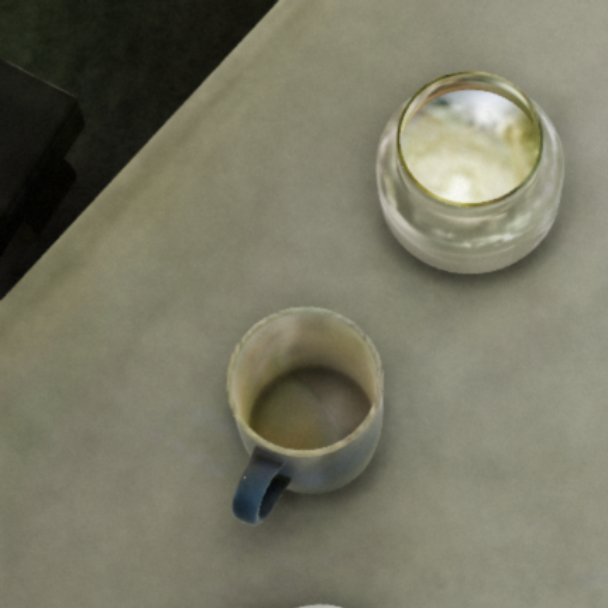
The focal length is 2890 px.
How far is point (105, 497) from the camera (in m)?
1.181
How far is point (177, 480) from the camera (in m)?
1.184
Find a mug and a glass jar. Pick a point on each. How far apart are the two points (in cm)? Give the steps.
Mug: pixel (291, 394), depth ≈ 118.8 cm
Glass jar: pixel (497, 188), depth ≈ 118.0 cm
Offset in the image plane ≈ 11.9 cm
Depth offset = 118.8 − 118.0 = 0.8 cm
Straight-line distance = √(offset in the image plane² + depth offset²) = √(11.9² + 0.8²) = 11.9 cm
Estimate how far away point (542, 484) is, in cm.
118.3
